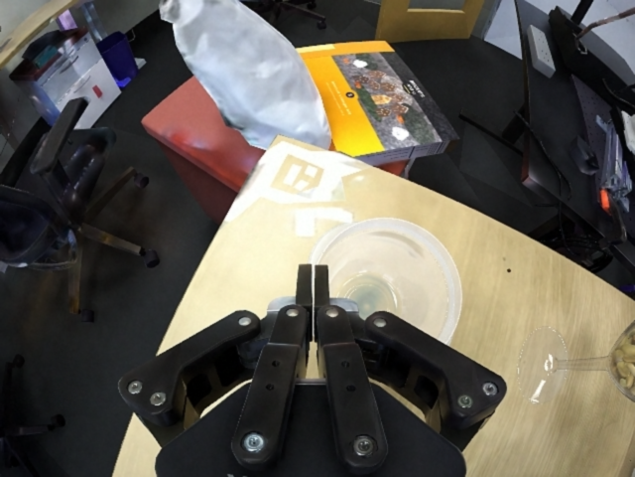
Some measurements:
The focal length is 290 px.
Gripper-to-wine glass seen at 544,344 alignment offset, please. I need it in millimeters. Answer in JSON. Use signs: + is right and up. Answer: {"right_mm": 222, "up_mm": -94}
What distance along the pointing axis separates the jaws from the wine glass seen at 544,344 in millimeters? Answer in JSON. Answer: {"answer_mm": 13}
